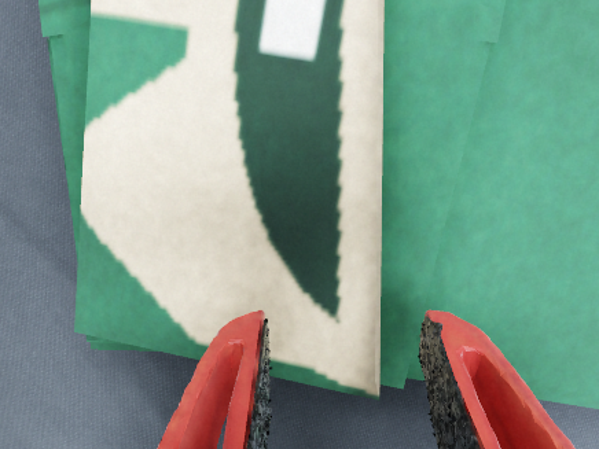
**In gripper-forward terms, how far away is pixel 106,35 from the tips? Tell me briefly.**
The along-axis distance from the fingertips to pixel 106,35 works out to 1.7 in.

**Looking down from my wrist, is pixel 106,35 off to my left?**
yes

